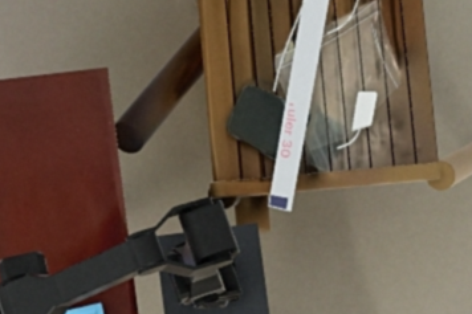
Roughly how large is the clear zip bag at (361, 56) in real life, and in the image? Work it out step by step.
Real size ≈ 20.8 cm
Opposite edges: (347, 137), (372, 1)
Apparent size = √((372 − 347)² + (137 − 1)²) = 138 px
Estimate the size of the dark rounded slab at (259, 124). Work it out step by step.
Real size ≈ 8.5 cm
Opposite edges: (249, 145), (274, 94)
Apparent size = √((274 − 249)² + (145 − 94)²) = 57 px
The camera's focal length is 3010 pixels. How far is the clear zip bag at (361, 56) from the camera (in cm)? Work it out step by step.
Depth = focal length × real size ÷ apparent size = 3010 × 20.8 ÷ 138 = 453.7 cm
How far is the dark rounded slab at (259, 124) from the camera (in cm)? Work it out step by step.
Depth = focal length × real size ÷ apparent size = 3010 × 8.5 ÷ 57 = 448.9 cm
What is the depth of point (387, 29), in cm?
445.5
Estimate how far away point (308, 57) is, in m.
4.438
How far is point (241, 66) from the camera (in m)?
4.452
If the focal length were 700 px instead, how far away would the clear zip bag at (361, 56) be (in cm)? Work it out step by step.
Depth = focal length × real size ÷ apparent size = 700 × 20.8 ÷ 138 = 105.5 cm
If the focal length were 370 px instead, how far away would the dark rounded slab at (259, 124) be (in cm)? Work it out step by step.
Depth = focal length × real size ÷ apparent size = 370 × 8.5 ÷ 57 = 55.2 cm
